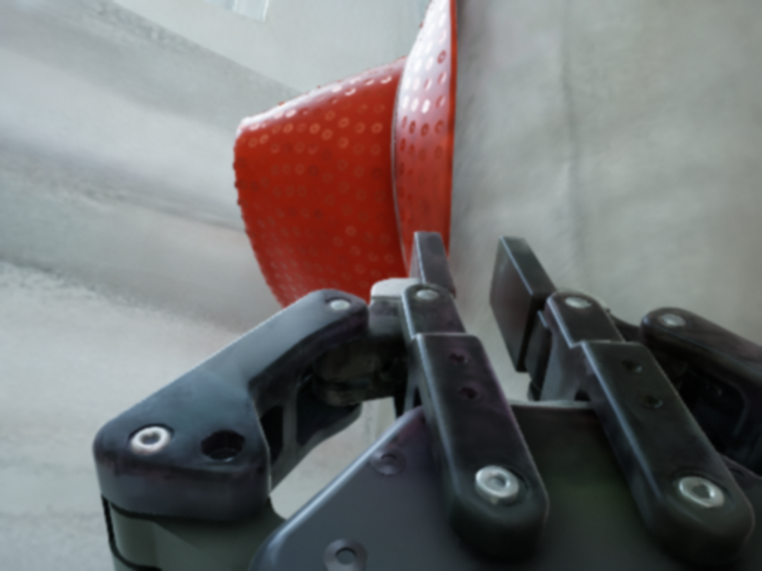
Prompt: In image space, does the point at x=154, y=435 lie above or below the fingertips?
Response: The point at x=154, y=435 appears below the fingertips in the picture.

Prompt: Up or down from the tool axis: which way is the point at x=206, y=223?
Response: It's down.

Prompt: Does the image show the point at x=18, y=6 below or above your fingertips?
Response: The point at x=18, y=6 appears above the fingertips in the image.

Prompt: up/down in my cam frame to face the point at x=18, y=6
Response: Up from the camera's view.

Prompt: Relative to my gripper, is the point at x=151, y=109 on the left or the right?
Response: It's left for the point at x=151, y=109.

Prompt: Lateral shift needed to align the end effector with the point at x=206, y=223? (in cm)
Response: Looks like 14.1 cm to the left.

